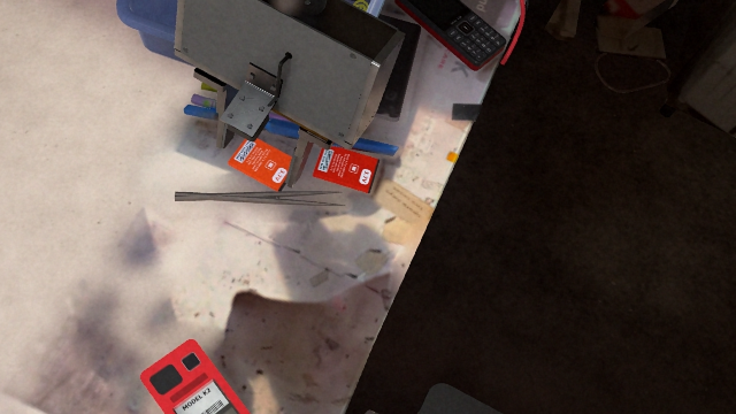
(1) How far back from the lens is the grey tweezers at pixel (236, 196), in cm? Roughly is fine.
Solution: 62
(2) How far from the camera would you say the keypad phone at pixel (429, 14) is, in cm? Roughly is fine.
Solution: 73
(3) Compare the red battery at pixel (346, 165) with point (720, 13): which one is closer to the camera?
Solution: red battery at pixel (346, 165)
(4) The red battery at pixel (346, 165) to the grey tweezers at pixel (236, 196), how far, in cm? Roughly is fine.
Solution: 10
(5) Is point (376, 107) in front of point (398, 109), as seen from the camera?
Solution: Yes
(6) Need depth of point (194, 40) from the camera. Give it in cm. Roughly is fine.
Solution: 53
